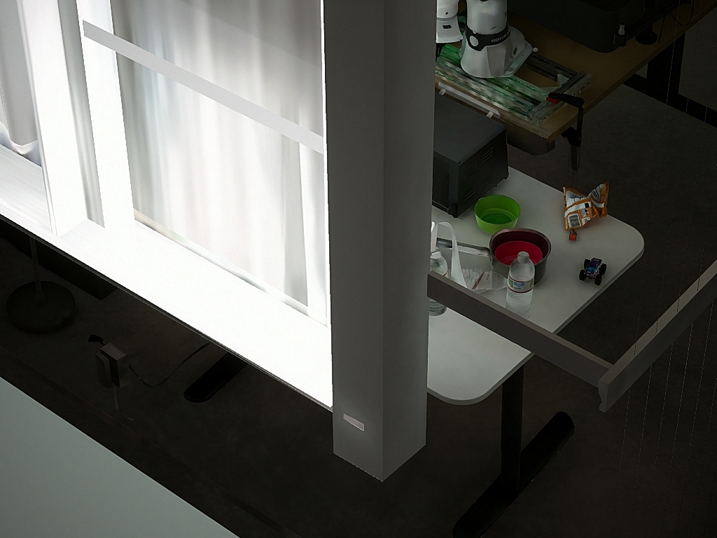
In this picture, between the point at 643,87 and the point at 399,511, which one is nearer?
the point at 399,511

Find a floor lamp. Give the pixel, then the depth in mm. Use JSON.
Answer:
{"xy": [36, 313], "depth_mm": 5523}

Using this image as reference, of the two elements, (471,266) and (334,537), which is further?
(334,537)

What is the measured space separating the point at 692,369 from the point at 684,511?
1.824 feet

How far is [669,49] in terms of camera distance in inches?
239.02

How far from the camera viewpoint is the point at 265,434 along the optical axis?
17.021ft

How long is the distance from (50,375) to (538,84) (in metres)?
1.662

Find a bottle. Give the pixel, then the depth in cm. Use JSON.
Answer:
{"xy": [517, 268], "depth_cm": 433.5}

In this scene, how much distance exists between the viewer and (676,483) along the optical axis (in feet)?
16.547

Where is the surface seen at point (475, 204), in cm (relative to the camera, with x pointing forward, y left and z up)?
(471.1, -30.3, 16.7)

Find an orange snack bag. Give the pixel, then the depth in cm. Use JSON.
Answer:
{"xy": [580, 216], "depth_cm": 469.9}

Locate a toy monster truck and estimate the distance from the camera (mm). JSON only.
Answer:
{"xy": [588, 267], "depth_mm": 4533}

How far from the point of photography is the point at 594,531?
4.918 meters

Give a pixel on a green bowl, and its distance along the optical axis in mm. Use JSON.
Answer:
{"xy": [485, 209], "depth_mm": 4752}

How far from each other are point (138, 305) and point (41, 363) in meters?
0.366

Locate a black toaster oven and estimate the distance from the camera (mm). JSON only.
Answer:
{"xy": [460, 177], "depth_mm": 4624}

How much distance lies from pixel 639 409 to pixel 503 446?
0.581m

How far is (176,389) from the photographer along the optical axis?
209.55 inches

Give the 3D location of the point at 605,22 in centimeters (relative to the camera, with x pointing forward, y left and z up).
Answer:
(524.9, -71.0, 70.8)

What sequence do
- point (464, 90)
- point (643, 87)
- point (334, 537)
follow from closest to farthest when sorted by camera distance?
1. point (334, 537)
2. point (464, 90)
3. point (643, 87)

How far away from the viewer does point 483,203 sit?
4.740 metres

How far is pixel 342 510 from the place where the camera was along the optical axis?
497.6 centimetres

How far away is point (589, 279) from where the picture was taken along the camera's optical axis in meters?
4.561
